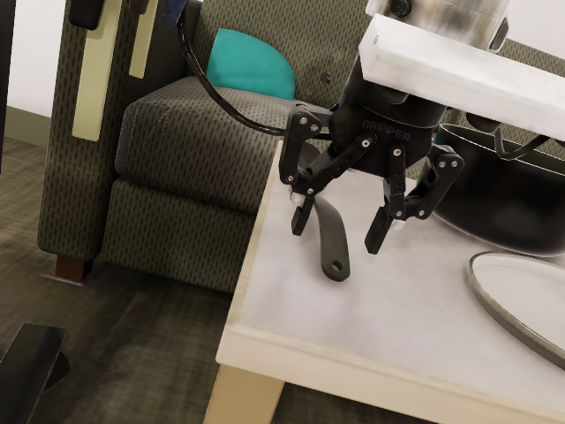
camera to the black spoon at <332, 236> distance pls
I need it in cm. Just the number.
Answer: 42.7
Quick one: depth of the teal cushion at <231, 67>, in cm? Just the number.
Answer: 116.0
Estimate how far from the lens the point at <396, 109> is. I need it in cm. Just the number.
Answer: 32.7
